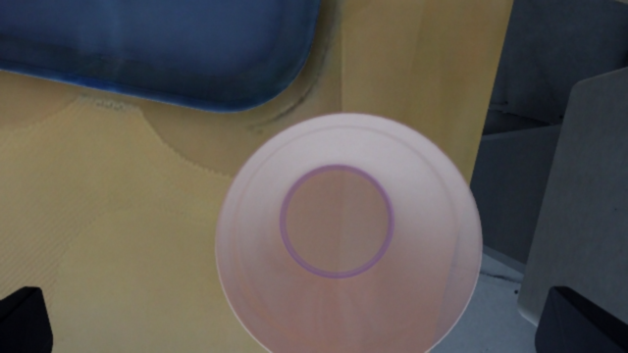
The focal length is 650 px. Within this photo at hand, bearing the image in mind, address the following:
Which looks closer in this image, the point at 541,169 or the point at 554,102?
the point at 541,169

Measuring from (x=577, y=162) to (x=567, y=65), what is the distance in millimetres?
393

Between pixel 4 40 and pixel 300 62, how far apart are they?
0.372 ft

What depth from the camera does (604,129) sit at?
367 mm

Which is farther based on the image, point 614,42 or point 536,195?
point 614,42

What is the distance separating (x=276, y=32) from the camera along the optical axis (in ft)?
0.816

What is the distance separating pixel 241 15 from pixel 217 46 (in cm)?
1.5

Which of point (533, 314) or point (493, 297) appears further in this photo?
point (493, 297)

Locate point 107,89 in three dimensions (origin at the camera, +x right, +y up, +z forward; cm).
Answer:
(-7.6, 3.2, 23.7)

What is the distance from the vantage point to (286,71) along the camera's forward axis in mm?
238

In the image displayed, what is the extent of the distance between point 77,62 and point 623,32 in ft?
2.239

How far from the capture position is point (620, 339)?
0.091 meters

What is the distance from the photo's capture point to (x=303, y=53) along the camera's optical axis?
9.33 inches

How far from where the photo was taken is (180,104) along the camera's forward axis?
23.7 cm

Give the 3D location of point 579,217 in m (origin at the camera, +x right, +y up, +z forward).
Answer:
(0.153, -0.023, 0.372)

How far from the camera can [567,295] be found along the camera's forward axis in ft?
0.353

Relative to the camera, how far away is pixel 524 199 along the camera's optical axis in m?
0.521
